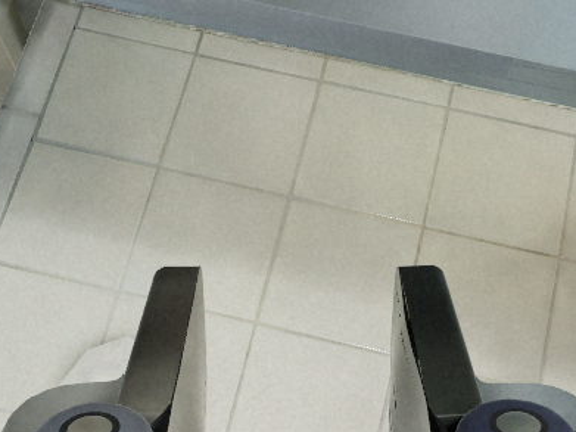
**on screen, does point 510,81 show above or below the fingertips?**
above

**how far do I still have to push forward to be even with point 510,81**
15.3 cm

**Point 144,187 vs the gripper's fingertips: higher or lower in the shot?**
higher

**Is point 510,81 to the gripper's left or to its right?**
right

